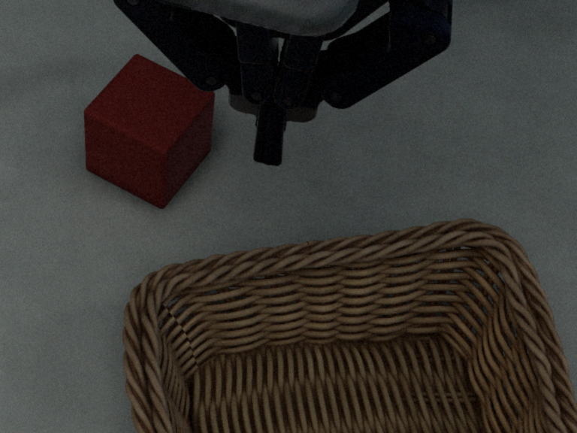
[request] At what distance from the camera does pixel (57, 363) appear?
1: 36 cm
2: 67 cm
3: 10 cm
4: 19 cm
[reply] 2
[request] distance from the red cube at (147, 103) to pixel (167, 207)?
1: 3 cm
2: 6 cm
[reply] 2
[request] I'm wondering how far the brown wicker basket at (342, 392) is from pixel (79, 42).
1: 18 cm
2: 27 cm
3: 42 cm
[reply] 2
